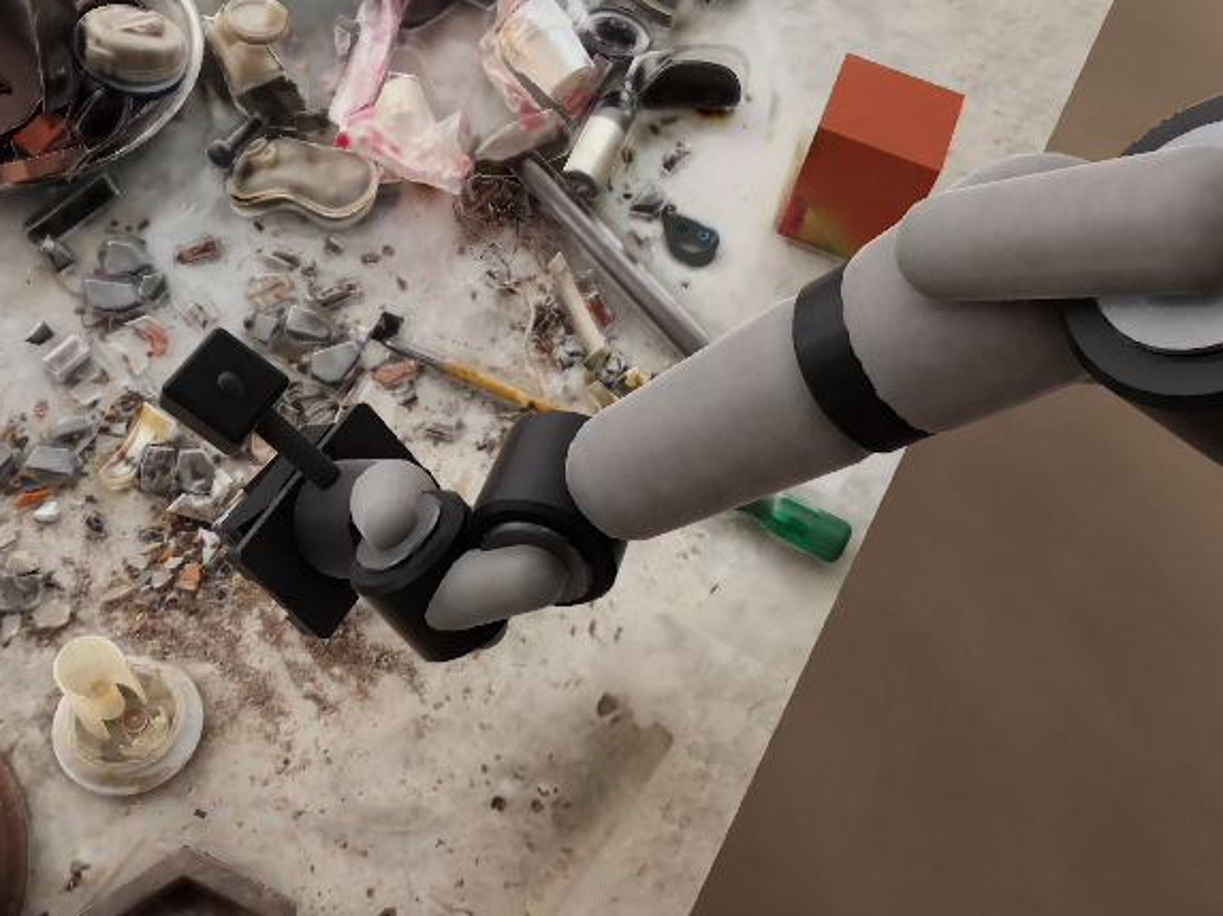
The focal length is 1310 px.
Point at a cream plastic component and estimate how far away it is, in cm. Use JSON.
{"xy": [176, 712], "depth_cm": 66.1}
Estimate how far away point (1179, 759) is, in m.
1.568
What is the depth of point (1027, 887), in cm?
146.8
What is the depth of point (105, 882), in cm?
63.9
